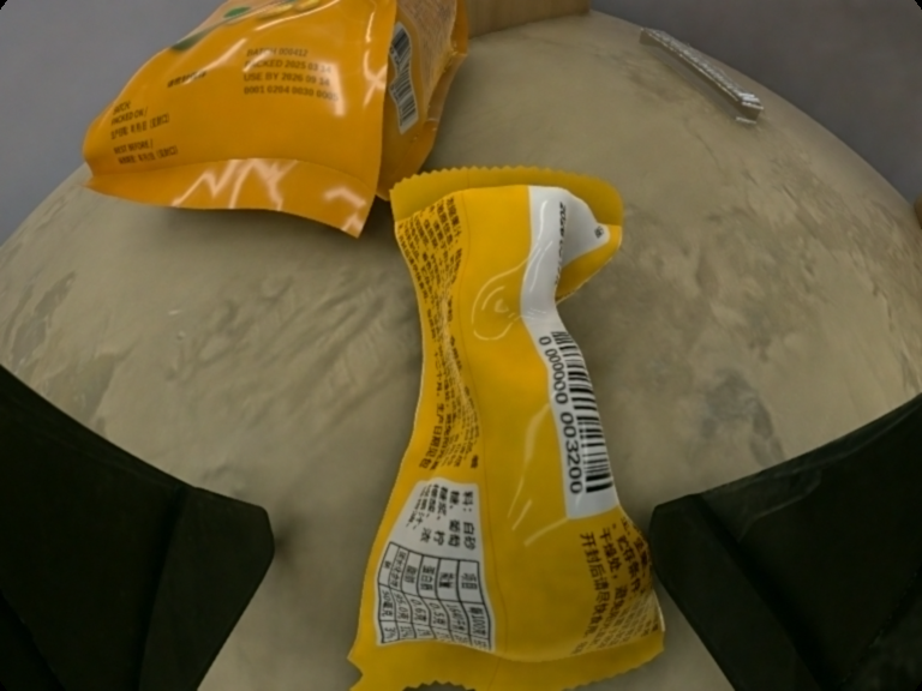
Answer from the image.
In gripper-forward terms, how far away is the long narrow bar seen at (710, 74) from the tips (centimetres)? Roughly 15.2 centimetres.
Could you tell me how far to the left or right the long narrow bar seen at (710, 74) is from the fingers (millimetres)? Right: 164 millimetres.
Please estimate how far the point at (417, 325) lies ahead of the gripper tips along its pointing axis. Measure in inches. Roughly 1.7 inches.
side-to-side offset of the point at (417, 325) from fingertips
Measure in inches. Left: 0.5 inches.
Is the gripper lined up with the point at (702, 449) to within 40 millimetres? No.
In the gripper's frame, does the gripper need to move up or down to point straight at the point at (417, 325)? Up.
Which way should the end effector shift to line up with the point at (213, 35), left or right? Left.
